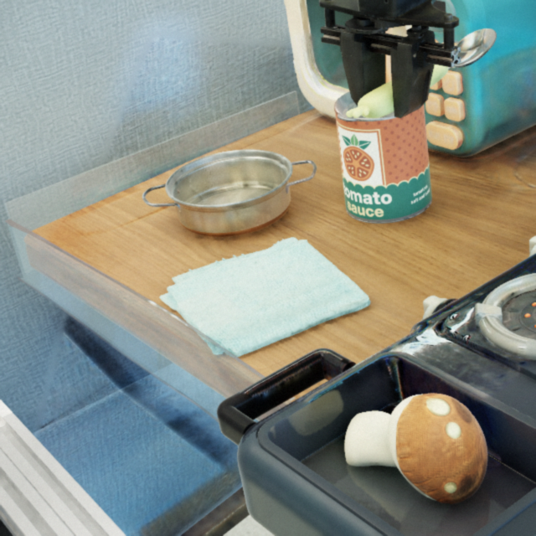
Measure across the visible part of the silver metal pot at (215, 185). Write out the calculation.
True span ≈ 11.4 cm
Edge pixels: (165, 206), (313, 177)
Span in the image = √((313 - 165)² + (206 - 177)²) = 151 px
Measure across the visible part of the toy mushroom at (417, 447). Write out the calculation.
True span ≈ 4.3 cm
Edge pixels: (405, 478), (440, 393)
Span in the image = √((440 - 405)² + (478 - 393)²) = 92 px
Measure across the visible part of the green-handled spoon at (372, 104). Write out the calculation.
True span ≈ 1.8 cm
Edge pixels: (366, 93), (379, 117)
Span in the image = √((379 - 366)² + (117 - 93)²) = 27 px
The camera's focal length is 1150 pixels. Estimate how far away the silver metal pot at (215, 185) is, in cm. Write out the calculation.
Distance from the camera = focal length · true span / span in the image = 1150 · 11.4 / 151 = 86.8 cm
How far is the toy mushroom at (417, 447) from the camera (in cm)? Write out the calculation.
Distance from the camera = focal length · true span / span in the image = 1150 · 4.3 / 92 = 53.8 cm
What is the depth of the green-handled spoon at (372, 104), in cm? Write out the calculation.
Distance from the camera = focal length · true span / span in the image = 1150 · 1.8 / 27 = 76.7 cm
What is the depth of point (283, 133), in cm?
101.8
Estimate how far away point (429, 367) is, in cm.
59.4
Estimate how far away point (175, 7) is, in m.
1.15
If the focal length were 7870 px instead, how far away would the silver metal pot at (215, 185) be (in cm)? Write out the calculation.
Distance from the camera = focal length · true span / span in the image = 7870 · 11.4 / 151 = 594.2 cm
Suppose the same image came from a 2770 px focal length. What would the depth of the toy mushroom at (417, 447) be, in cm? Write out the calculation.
Distance from the camera = focal length · true span / span in the image = 2770 · 4.3 / 92 = 129.5 cm
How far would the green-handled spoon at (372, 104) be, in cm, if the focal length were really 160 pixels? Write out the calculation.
Distance from the camera = focal length · true span / span in the image = 160 · 1.8 / 27 = 10.7 cm
